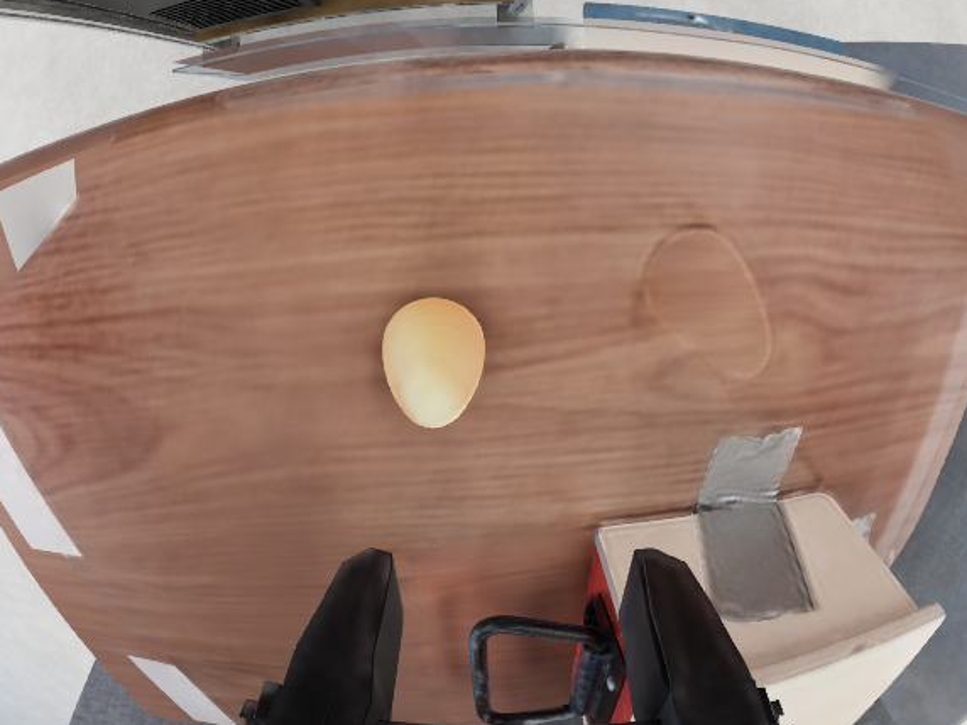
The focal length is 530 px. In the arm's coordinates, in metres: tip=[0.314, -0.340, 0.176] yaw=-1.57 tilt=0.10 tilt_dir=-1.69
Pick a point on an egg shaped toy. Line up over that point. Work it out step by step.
Egg shaped toy: pixel (418, 372)
Going straight down, the gripper lands at: (482, 392)
Gap right in the image: about -0.020 m
Gap up in the image: about 0.029 m
Image right, in the arm's axes = (cos(yaw), sin(yaw)) = (cos(-1.57), sin(-1.57)) = (0.001, -1.000)
Image up, in the arm's axes = (-sin(yaw), cos(yaw)) = (1.000, 0.001)
Move = gap right * image right + gap up * image up = -0.020 * (0.001, -1.000) + 0.029 * (1.000, 0.001) = (0.029, 0.020) m
New position = tip + move = (0.314, -0.340) + (0.029, 0.020) = (0.343, -0.320) m
Length of the move = sqrt(0.029^2 + 0.020^2) = 0.035 m
Lined up before the move (within 0.02 m)? 0.035 >= 0.02, so no
